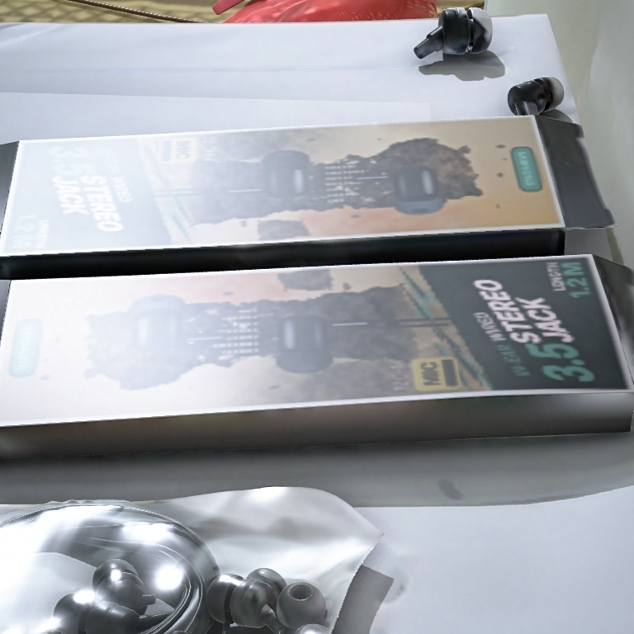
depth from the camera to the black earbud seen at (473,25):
0.701 meters
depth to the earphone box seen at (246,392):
0.505 meters
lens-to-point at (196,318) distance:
0.535 meters
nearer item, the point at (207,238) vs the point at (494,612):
The point at (494,612)
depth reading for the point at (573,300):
0.536 meters
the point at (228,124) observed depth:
0.664 meters
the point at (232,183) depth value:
0.595 meters
